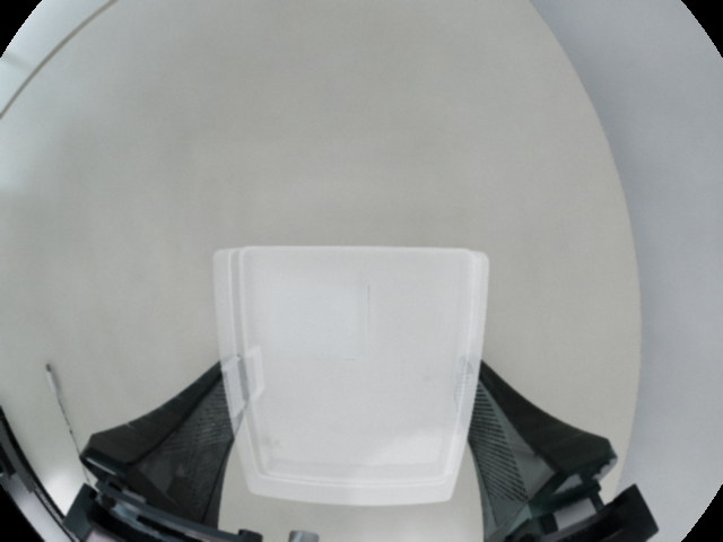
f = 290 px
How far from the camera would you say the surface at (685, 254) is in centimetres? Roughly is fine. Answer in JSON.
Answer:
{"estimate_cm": 9}
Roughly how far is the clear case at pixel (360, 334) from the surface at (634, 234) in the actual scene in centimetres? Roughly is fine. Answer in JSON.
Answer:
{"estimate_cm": 20}
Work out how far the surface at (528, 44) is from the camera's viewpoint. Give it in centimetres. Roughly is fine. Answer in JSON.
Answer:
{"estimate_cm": 13}
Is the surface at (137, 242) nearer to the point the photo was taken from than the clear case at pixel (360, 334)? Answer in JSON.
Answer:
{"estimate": false}
